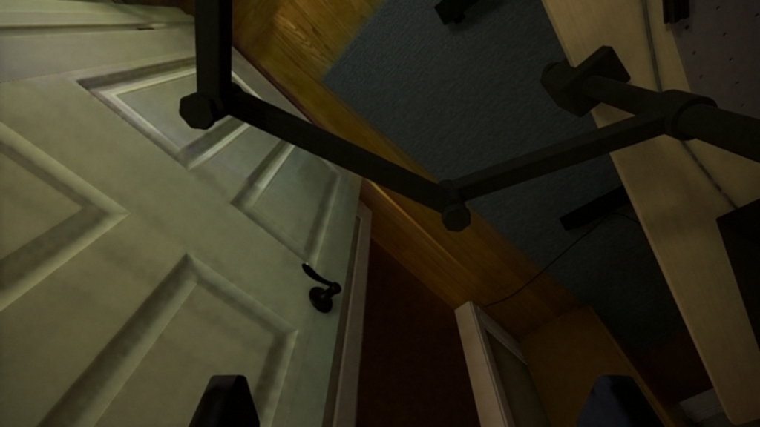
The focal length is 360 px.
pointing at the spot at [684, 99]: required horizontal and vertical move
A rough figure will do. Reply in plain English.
Translate 0.27 m to the right and 0.01 m up.
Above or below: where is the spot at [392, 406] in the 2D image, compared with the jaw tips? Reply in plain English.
In the 2D image, the spot at [392, 406] is below the jaw tips.
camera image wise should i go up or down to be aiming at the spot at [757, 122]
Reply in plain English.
I'd say up.
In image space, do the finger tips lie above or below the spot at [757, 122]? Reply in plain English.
The finger tips appear below the spot at [757, 122] in the picture.
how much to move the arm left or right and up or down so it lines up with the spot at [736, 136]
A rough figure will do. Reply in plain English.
Go 0.27 m to the right and 0.00 m up.
